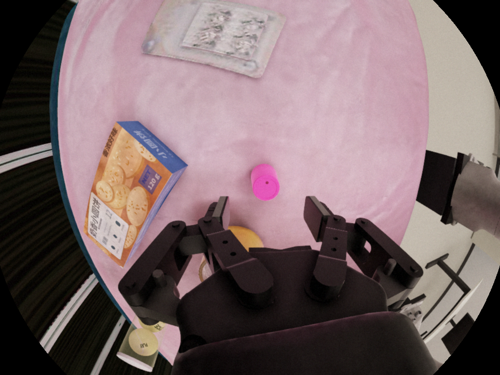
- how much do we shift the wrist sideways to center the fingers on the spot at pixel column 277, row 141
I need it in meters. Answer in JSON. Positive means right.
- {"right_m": 0.017}
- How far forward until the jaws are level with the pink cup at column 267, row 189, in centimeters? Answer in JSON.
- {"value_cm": 3.2}
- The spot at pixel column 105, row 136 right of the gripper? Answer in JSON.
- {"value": false}
